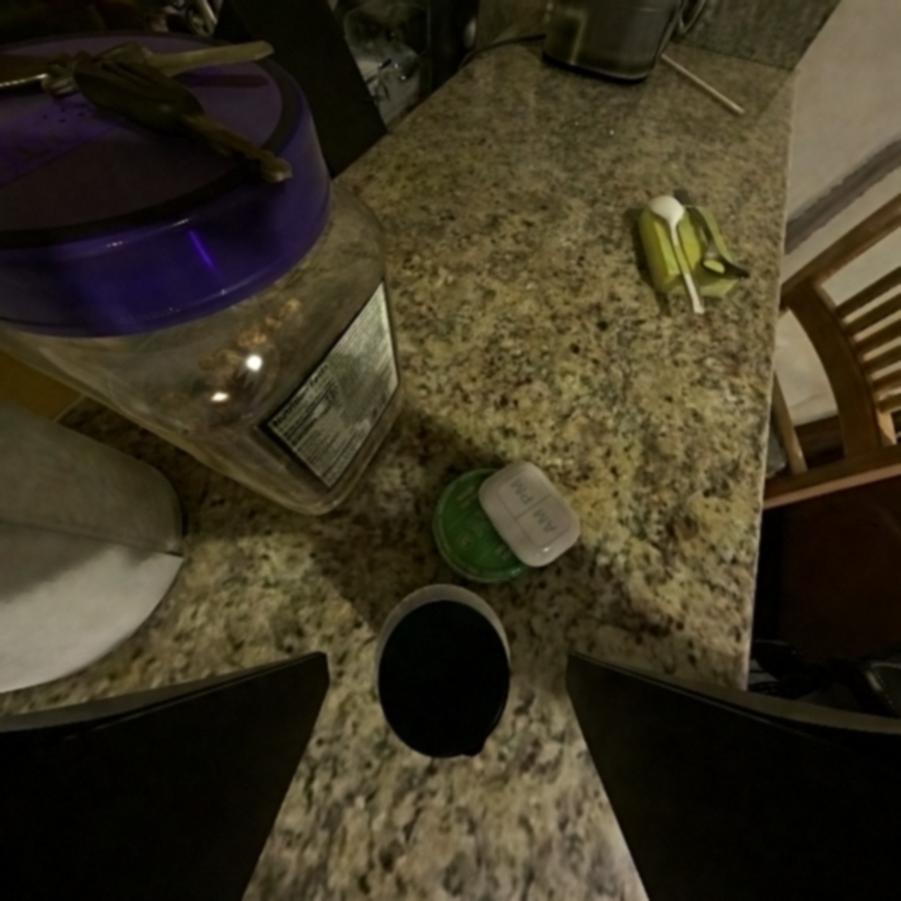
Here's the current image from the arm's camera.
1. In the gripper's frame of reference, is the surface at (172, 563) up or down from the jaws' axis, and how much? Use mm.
35mm down
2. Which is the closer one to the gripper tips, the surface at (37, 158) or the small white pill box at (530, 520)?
the small white pill box at (530, 520)
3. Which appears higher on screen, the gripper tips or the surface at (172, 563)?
the surface at (172, 563)
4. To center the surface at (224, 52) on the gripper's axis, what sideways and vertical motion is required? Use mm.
61mm left, 165mm up
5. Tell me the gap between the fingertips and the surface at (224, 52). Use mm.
181mm
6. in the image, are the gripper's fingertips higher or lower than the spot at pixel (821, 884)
higher
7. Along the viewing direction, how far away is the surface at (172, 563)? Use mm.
194mm
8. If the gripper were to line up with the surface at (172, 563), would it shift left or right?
left
